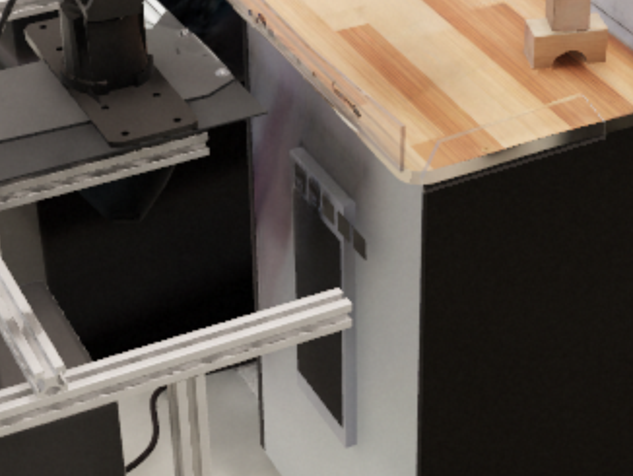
Question: Which one is closer up, the point at <253, 352> or the wooden block at <546, 47>?
Answer: point at <253, 352>

Question: Which one is closer up, the point at <59, 164> or the point at <544, 342>?
Answer: point at <59, 164>

Question: Range to the plain wooden cube at <562, 6>? Measure in metres. Digits only.
Answer: 1.39

